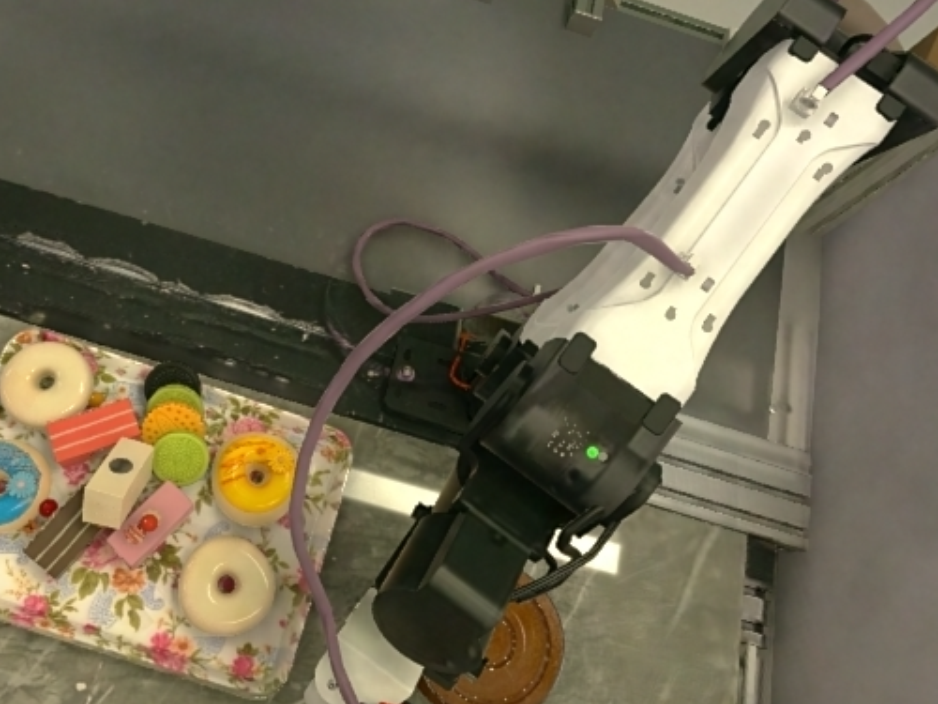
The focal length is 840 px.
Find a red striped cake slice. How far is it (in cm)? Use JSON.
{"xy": [96, 436], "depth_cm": 65.1}
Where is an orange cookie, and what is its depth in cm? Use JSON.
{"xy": [179, 413], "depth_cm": 66.3}
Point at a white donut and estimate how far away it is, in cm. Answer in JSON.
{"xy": [30, 372], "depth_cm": 66.0}
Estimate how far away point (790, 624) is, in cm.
73.9
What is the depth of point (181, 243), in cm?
74.7
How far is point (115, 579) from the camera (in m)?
0.644
